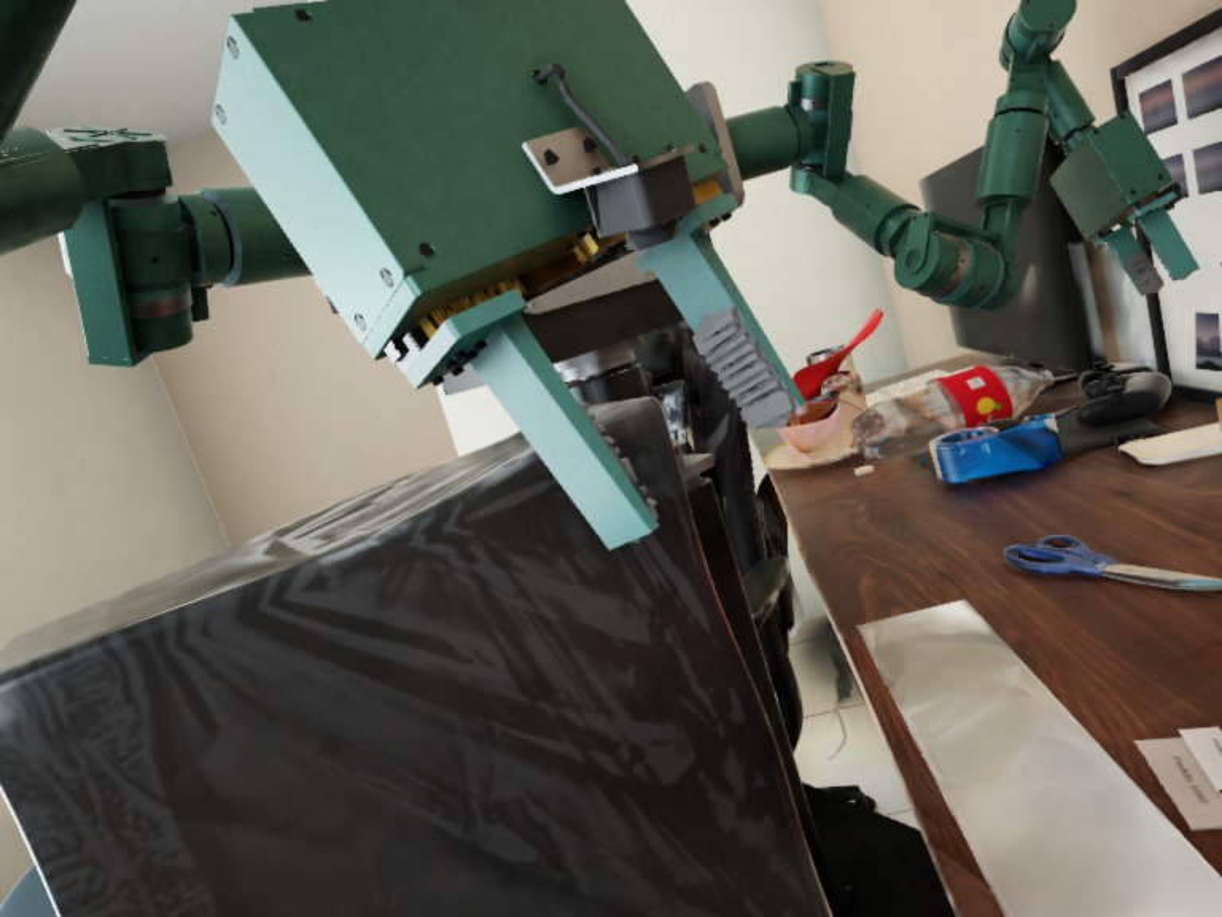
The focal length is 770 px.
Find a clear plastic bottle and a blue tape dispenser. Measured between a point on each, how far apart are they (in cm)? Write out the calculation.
Clear plastic bottle: pixel (1007, 397), depth ~ 118.2 cm
Blue tape dispenser: pixel (1038, 437), depth ~ 97.2 cm
Gap in the image plane ~ 9.7 cm
Depth gap = 118.2 - 97.2 = 21.0 cm
Total distance = sqrt(gap in the image plane**2 + depth gap**2) = sqrt(9.7**2 + 21.0**2) = 23.1 cm
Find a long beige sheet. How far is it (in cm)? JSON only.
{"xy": [1031, 793], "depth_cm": 45.2}
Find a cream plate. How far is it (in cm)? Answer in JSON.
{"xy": [778, 462], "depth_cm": 139.6}
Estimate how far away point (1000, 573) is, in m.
0.737
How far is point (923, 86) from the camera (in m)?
1.748
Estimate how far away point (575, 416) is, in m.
0.227
